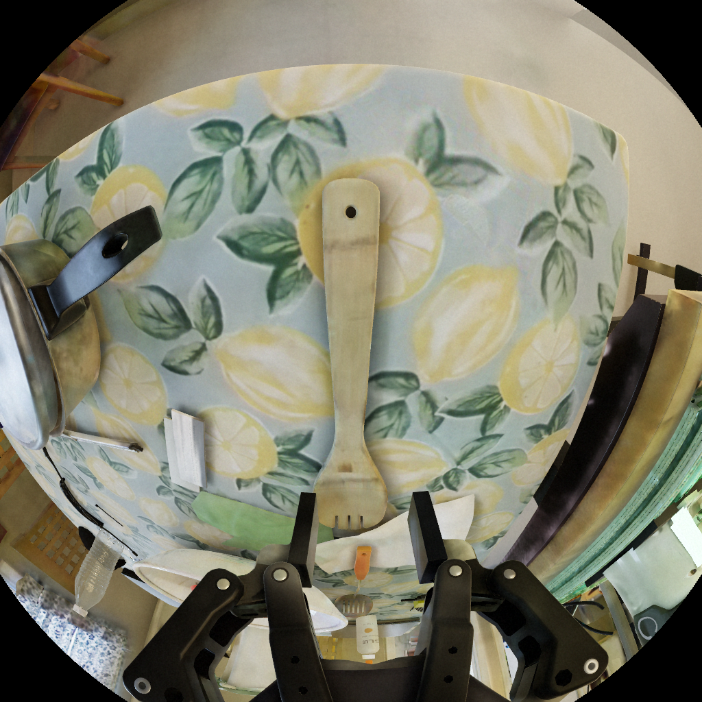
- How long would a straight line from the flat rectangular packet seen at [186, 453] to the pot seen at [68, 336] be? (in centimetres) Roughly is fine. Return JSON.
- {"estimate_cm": 13}
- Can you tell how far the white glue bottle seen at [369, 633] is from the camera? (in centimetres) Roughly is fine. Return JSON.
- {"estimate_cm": 42}
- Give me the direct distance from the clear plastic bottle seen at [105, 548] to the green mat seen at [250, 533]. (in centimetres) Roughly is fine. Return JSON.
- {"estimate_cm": 38}
